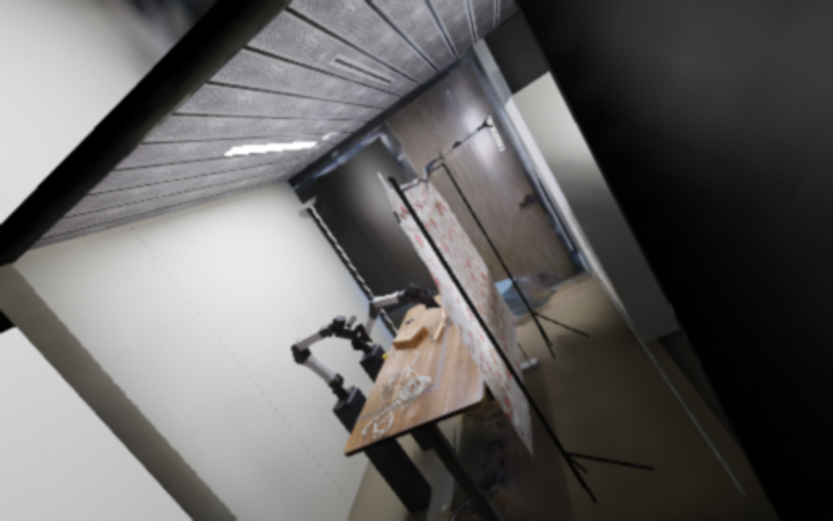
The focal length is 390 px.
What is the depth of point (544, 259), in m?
3.988
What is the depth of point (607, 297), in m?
3.323
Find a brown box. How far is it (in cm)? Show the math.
Pixel: (410, 336)
Edges: (398, 349), (422, 325)
Span in the image = sqrt((422 - 398)^2 + (349 - 325)^2) = 34 px
Actual span ≈ 22.3 cm
Distance = focal length * actual span / span in the image = 390 * 22.3 / 34 = 255.8 cm
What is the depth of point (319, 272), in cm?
391.5
